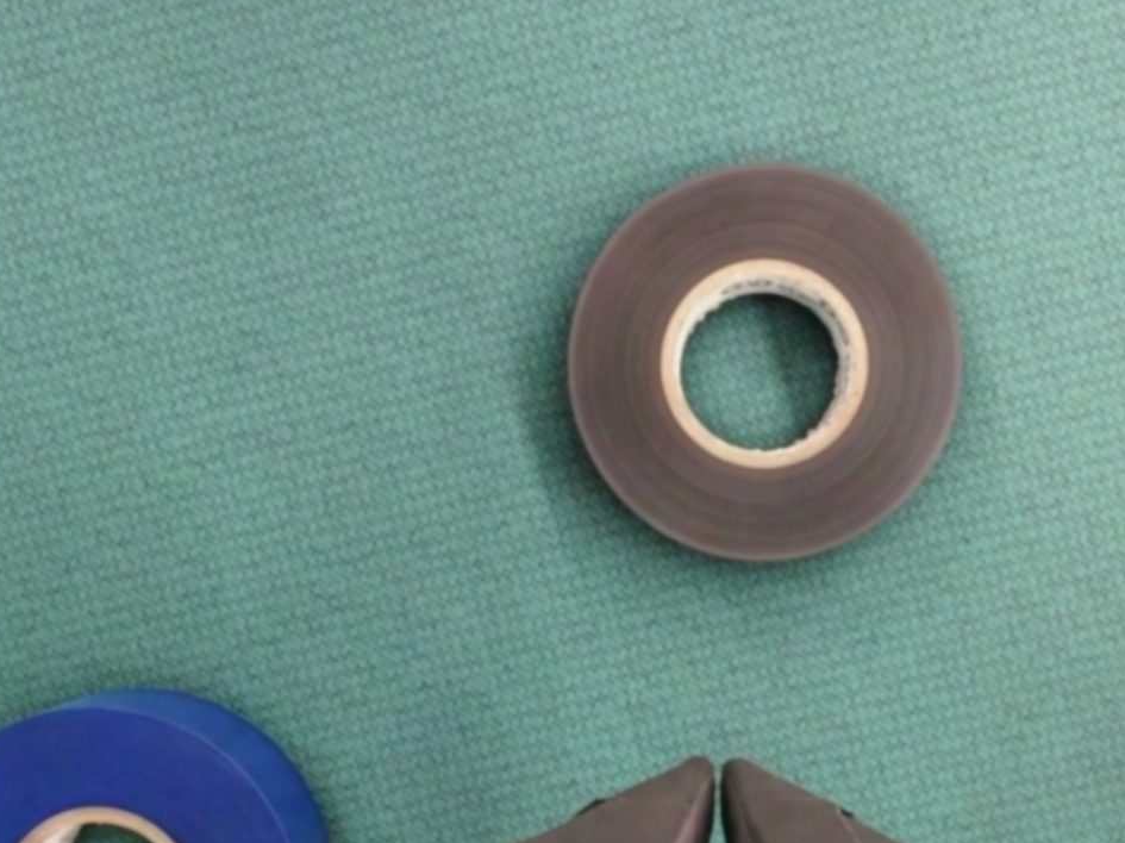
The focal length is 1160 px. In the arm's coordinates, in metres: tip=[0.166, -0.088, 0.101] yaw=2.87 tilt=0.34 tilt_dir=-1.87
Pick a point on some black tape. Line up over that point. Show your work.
Black tape: pixel (683, 256)
Spot straight below the gripper: (713, 686)
Gap right in the picture ≈ -0.008 m
Gap up in the picture ≈ 0.081 m
Picture right, in the arm's axes = (cos(yaw), sin(yaw)) = (cos(2.87), sin(2.87)) = (-0.963, 0.268)
Picture up, in the arm's axes = (-sin(yaw), cos(yaw)) = (-0.268, -0.963)
Move = gap right * picture right + gap up * picture up = -0.008 * (-0.963, 0.268) + 0.081 * (-0.268, -0.963) = (-0.014, -0.080) m
Goal = tip + move = (0.166, -0.088) + (-0.014, -0.080) = (0.152, -0.168) m
Distance to move = sqrt((-0.014)^2 + (-0.080)^2) = 0.081 m
Already lined up (within 0.02 m)? 0.081 >= 0.02, so no
